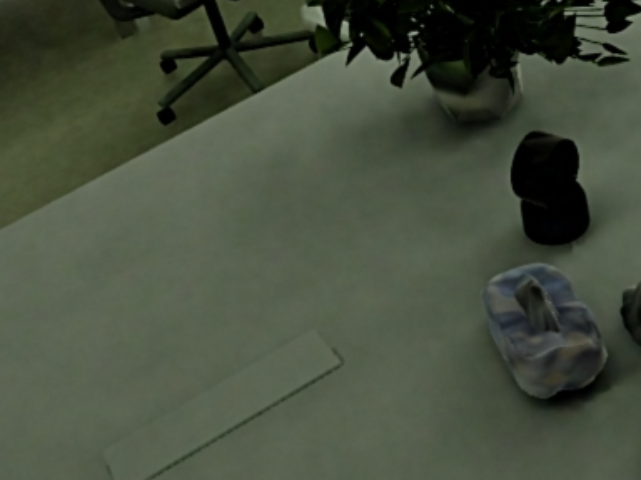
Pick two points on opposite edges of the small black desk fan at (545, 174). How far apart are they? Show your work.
Real span ≈ 14.8 cm
Edges: (537, 130), (559, 244)
Span in the image = √((559 − 537)² + (244 − 130)²) = 116 px
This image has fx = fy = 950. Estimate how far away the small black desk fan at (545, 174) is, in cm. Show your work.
Distance from the camera = focal length × real span / span in the image = 950 × 14.8 / 116 = 121.2 cm
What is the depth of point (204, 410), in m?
1.137
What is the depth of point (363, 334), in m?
1.163
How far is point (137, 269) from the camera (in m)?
1.397
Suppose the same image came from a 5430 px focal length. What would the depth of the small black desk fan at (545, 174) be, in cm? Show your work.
Distance from the camera = focal length × real span / span in the image = 5430 × 14.8 / 116 = 692.8 cm
